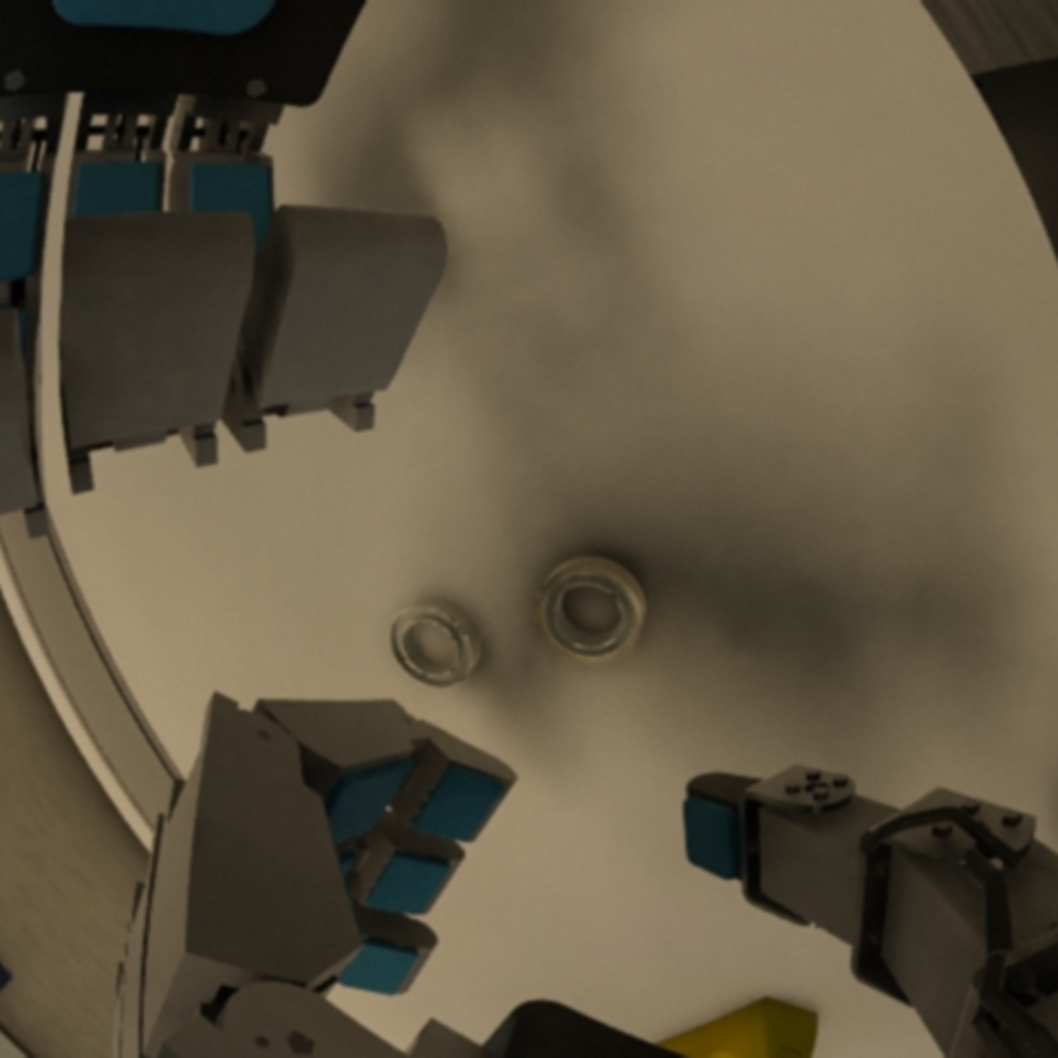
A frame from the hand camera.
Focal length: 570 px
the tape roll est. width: 0.04 meters.
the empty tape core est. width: 0.04 meters.
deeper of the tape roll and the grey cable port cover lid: The grey cable port cover lid.
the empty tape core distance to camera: 0.23 meters.
